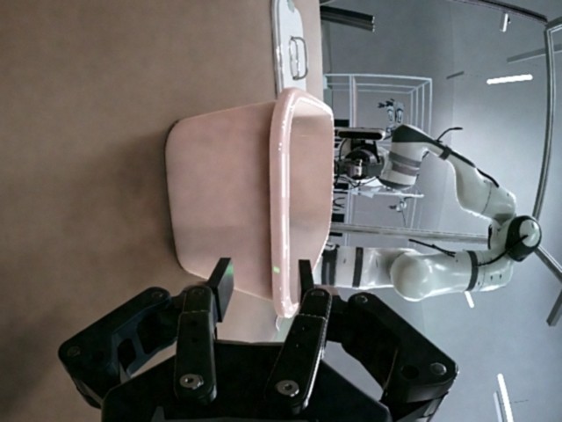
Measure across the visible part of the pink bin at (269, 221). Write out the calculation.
True size ~ 18.4 cm
Edges: (247, 105), (247, 293)
Size in the image = 293 - 105 = 188 px
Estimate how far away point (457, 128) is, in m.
0.617
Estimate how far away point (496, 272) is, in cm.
52.4
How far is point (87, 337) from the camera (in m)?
0.074
